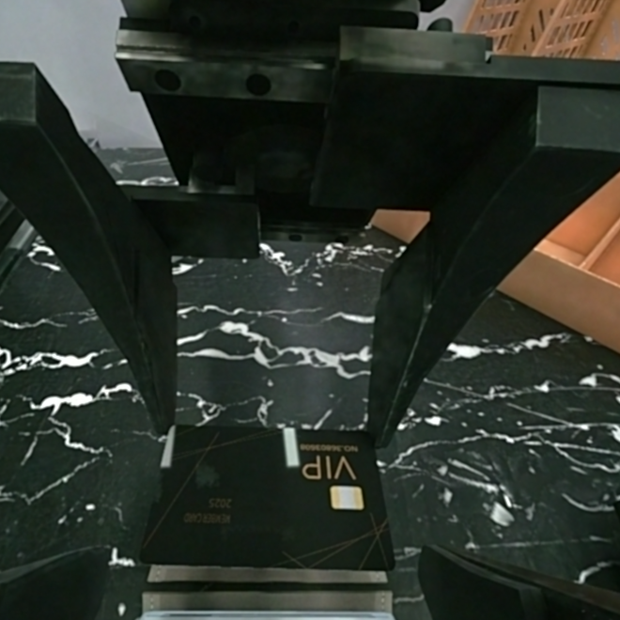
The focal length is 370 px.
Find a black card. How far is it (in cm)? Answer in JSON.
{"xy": [210, 475], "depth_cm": 14.3}
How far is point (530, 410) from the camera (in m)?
0.230
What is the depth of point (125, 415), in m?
0.222
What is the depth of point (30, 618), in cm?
7.4
